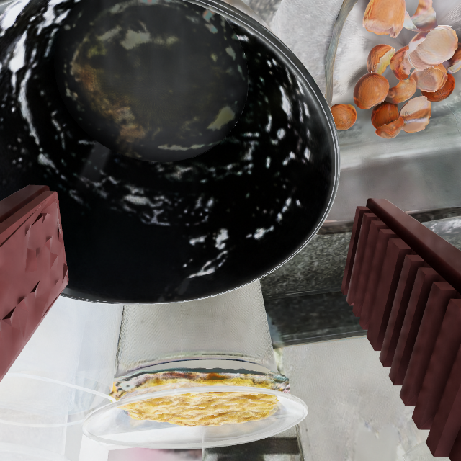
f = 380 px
### Tell me which is closer to the gripper: the clear round dish seen at <109, 428> or the surface at <19, 101>. Tell me briefly.
closer: the surface at <19, 101>

### If the gripper were to line up with the surface at <261, 153>, would it shift left or right? Answer in a sentence.
I'm going with right.

### How far left or right should I steer the arm to line up with the surface at <149, 288>? [mm] Tell me briefly.
54 mm left to line up with the surface at <149, 288>.

### What forward advance puts the fingertips level with the surface at <149, 288>? [mm] Tell me briefly.
191 mm or so.

